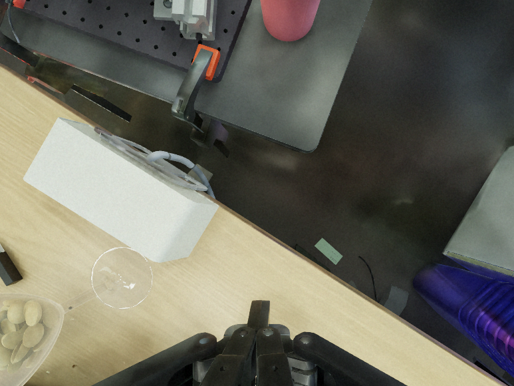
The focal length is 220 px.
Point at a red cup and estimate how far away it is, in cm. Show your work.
Pixel: (287, 17)
Opposite edges: (262, 13), (315, 13)
Size in pixels = 315 - 262 = 53 px
True size ≈ 6.3 cm
Depth = focal length × true size / size in pixels = 220 × 6.3 / 53 = 26.2 cm
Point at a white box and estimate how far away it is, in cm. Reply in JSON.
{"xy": [123, 205], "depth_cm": 22.9}
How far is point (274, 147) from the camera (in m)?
1.032
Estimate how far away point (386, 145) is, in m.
1.030
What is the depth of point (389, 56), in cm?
103.1
